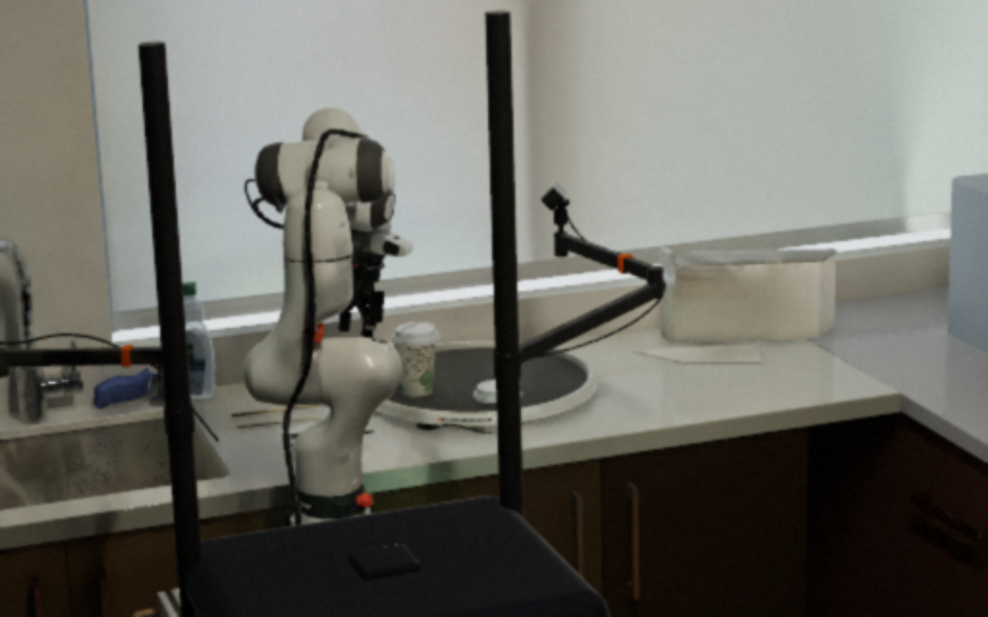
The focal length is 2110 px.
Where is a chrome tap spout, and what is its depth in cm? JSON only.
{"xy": [12, 249], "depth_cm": 386.2}
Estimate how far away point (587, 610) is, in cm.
298.1
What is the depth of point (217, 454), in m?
3.81
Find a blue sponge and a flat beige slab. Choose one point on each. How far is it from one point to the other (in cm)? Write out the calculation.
Blue sponge: at (120, 390), depth ≈ 405.4 cm
Flat beige slab: at (753, 357), depth ≈ 424.6 cm
Offset across the image ≈ 124.2 cm
Depth offset = 424.6 − 405.4 = 19.2 cm
Straight-line distance = √(offset across the image² + depth offset²) = √(124.2² + 19.2²) = 125.7 cm
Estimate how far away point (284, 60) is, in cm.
415.7
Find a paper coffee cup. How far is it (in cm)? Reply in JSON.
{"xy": [415, 359], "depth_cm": 398.1}
